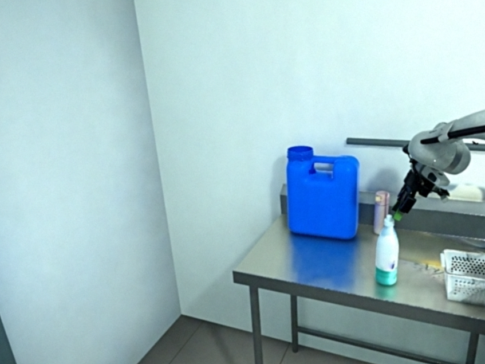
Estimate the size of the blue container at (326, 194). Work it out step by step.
Physical span ≈ 37.1 cm
Opposite edges: (320, 236), (323, 156)
Span in pixels = √((323 - 320)² + (236 - 156)²) = 80 px
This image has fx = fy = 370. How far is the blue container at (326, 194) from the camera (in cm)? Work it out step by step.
Distance = focal length · physical span / span in pixels = 370 · 37.1 / 80 = 171.6 cm
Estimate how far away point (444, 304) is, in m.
1.269
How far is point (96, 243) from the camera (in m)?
1.866
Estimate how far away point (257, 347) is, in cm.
164.9
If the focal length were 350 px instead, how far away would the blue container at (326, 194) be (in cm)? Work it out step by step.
Distance = focal length · physical span / span in pixels = 350 · 37.1 / 80 = 162.3 cm
